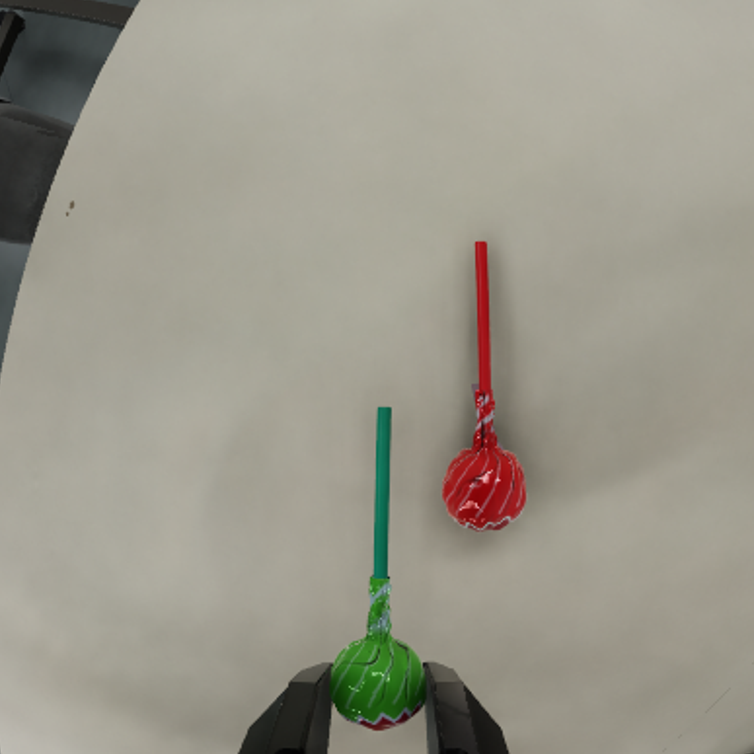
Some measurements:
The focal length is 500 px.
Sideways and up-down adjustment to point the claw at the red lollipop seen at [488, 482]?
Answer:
3.2 cm right / 5.6 cm up
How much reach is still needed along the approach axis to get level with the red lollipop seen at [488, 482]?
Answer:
1.3 cm
